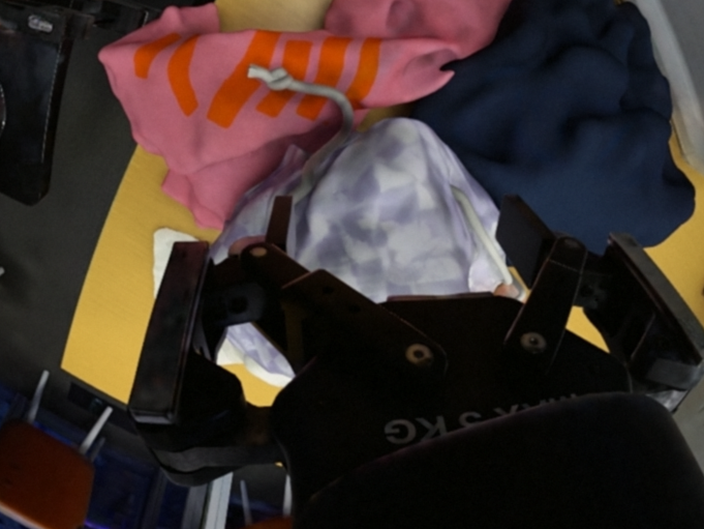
Q1. On which side, left or right, of the fingers is the white cord @ [277, 80]? Format: JSON
A1. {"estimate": "left"}

Q2. displacement to pixel [405, 2], fingertip origin, gripper axes
Give it in metres. Format: JSON Use signs: + is right and down and forward.
A2. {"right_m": 0.020, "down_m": -0.088, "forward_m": 0.107}

Q3. Give the fingertip-relative position of pixel [275, 122], gripper frame. Give it in metres. Format: JSON Use signs: + is right and down and forward.
A3. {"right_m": -0.057, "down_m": -0.022, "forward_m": 0.049}

